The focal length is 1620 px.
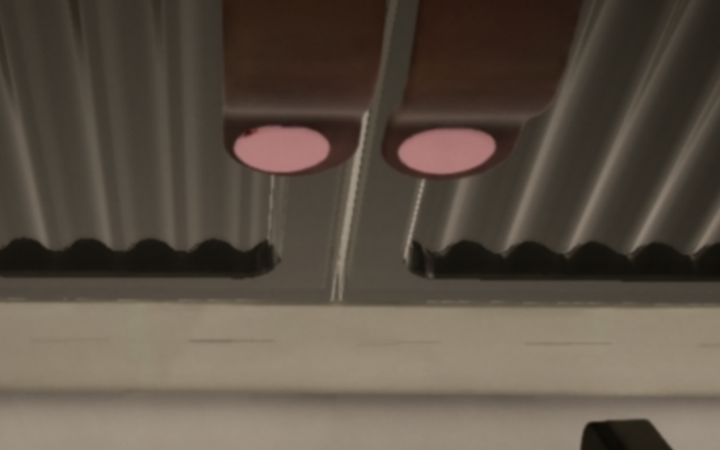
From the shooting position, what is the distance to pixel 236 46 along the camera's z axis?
19.8cm

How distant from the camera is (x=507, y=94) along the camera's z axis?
21.0cm

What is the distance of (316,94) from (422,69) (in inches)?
0.56

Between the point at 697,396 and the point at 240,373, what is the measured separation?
3.84 inches

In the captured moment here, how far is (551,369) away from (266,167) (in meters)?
0.108

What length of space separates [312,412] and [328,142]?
113mm

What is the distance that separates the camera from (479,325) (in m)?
0.314

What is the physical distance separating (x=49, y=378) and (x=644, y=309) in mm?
120

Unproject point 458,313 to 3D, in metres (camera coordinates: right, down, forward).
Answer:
(0.019, 0.017, 0.309)

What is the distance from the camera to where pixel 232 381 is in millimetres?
336

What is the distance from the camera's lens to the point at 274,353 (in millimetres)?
323

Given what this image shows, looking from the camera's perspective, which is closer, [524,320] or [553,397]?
[524,320]

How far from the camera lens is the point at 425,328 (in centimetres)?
31.5

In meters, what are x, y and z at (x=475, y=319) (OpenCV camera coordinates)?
(0.022, 0.018, 0.311)

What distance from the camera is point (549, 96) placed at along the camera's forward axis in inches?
8.33

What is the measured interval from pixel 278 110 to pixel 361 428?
136mm

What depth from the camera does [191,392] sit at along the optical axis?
0.341 metres

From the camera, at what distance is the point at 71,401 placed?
0.339 meters

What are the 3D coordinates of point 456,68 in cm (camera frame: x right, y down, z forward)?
(1.2, -2.0, 20.4)
